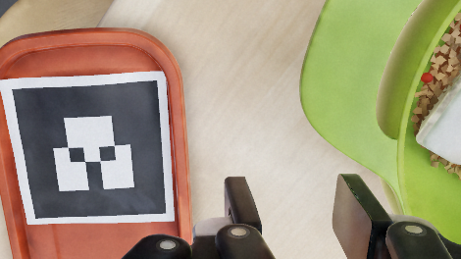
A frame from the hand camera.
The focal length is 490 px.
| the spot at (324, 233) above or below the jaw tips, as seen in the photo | below |
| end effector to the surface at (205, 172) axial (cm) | 12.3 |
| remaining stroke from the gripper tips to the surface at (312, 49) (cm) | 4.9 |
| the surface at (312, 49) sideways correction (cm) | right: 1.5 |
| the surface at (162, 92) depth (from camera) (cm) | 28.0 |
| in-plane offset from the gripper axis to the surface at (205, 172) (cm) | left: 2.4 and down: 4.0 |
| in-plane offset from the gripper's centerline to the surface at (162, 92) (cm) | left: 5.1 and up: 1.0 |
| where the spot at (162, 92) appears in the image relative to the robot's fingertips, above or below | above |
